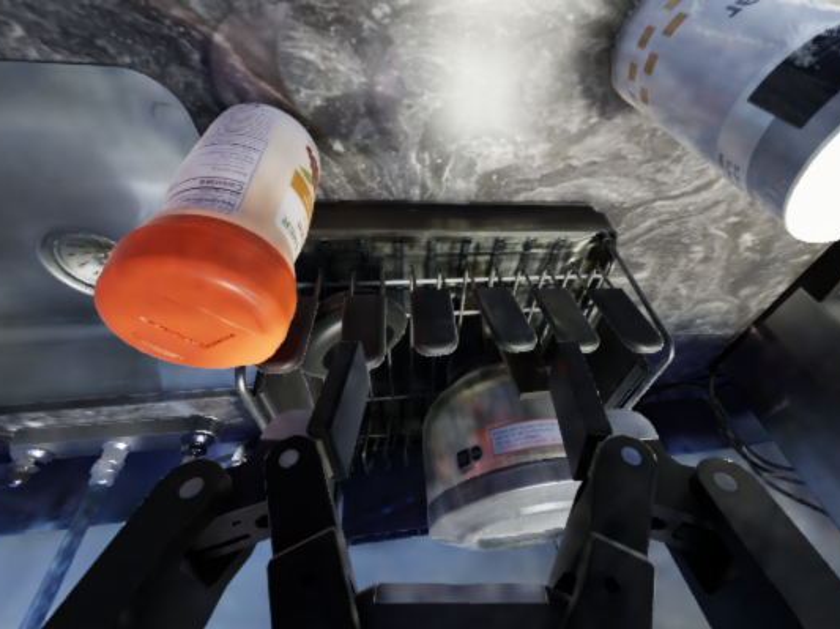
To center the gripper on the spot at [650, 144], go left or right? right
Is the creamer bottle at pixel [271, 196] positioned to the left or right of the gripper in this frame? left
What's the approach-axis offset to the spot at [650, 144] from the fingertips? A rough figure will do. 24 cm
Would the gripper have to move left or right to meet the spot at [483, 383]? right
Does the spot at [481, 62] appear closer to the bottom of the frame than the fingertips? no
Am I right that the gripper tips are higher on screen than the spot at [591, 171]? no
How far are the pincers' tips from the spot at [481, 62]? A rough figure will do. 22 cm
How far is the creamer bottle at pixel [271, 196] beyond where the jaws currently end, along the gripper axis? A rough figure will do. 9 cm
